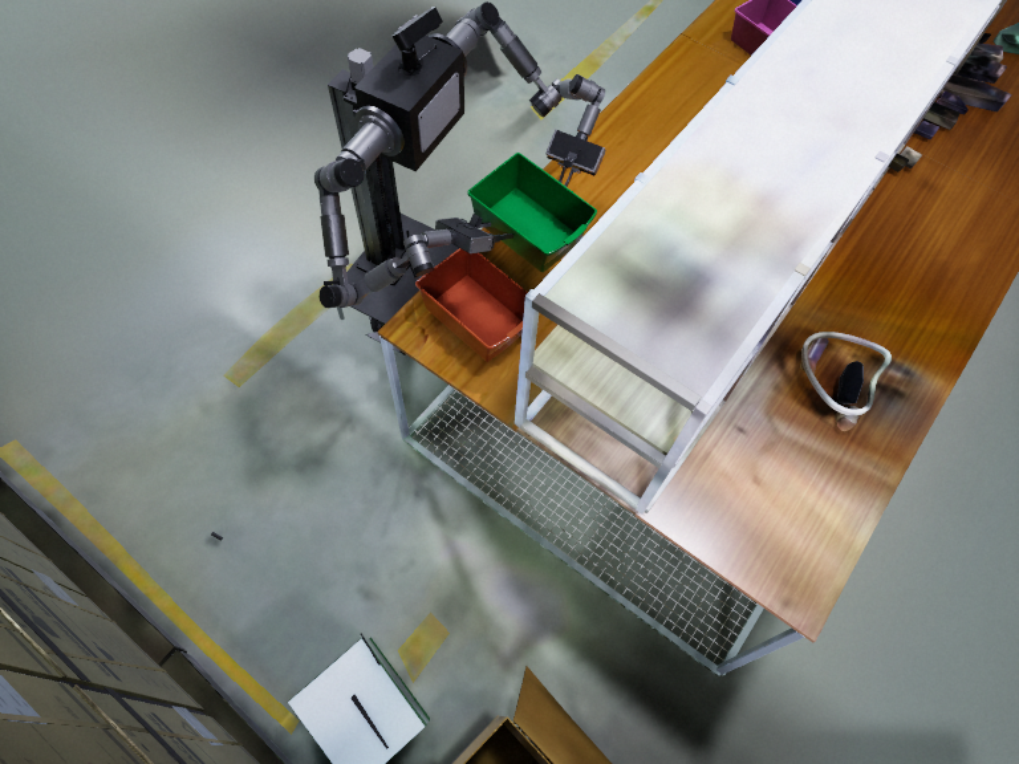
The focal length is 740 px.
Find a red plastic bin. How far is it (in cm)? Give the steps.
Pixel: (455, 293)
Edge pixels: (449, 330), (501, 271)
Apparent size = sqrt((501 - 449)^2 + (330 - 271)^2) = 79 px
Actual size: about 23.8 cm
Depth = focal length * actual size / apparent size = 740 * 23.8 / 79 = 222.9 cm
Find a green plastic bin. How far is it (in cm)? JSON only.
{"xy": [516, 190], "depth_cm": 234.3}
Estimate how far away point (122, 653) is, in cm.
222.9
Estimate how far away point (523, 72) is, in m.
2.353
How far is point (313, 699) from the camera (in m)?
2.333
